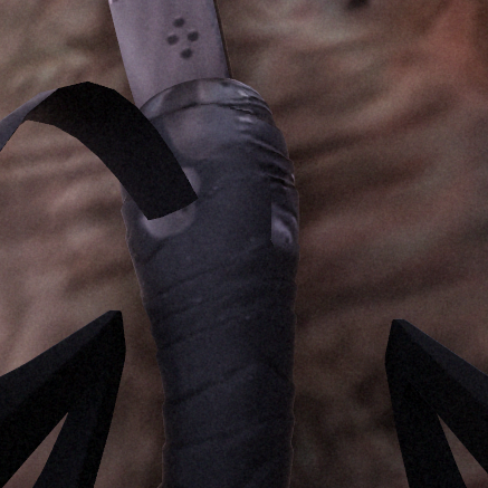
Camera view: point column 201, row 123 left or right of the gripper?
left
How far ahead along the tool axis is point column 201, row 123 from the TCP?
approximately 0.4 inches
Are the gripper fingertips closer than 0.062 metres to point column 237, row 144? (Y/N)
Y
